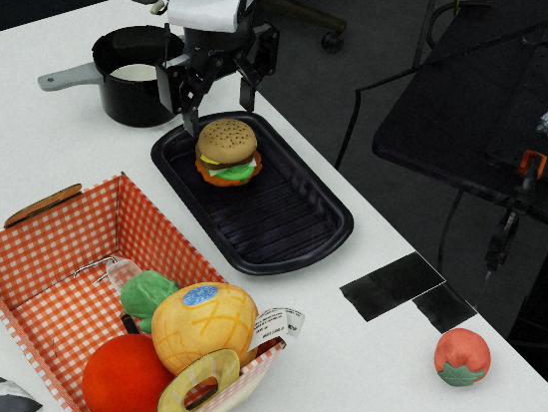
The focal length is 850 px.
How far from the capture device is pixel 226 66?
2.928 ft

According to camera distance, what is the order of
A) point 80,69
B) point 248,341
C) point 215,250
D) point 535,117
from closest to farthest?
point 248,341
point 215,250
point 80,69
point 535,117

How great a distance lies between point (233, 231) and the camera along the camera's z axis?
94.4cm

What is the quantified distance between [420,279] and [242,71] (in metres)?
0.295

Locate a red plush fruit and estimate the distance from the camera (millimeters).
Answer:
(108, 377), 720 millimeters

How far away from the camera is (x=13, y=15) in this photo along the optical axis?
1.745 m

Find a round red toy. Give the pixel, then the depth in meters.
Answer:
(454, 365), 0.805 meters

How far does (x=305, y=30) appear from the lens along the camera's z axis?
255.3 cm

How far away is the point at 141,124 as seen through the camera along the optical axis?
3.423ft

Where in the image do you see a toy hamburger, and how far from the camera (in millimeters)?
(229, 140), 952 millimeters

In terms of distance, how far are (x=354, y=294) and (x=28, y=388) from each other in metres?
0.337

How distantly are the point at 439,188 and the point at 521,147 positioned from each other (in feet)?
3.468

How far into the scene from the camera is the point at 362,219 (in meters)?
0.974

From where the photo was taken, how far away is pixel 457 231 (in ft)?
6.622

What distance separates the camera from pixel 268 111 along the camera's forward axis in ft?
3.600

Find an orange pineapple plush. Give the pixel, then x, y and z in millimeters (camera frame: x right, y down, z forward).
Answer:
(206, 313), at (-55, 88, 698)

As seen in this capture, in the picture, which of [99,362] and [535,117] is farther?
[535,117]

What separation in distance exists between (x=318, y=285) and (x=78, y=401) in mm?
272

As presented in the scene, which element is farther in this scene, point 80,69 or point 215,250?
point 80,69

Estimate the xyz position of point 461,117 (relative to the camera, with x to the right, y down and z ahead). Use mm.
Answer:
(248, -117, 1115)

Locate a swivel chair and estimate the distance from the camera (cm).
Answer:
(283, 4), 246.0 cm

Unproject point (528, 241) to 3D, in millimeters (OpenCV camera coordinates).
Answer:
(604, 85, 2010)
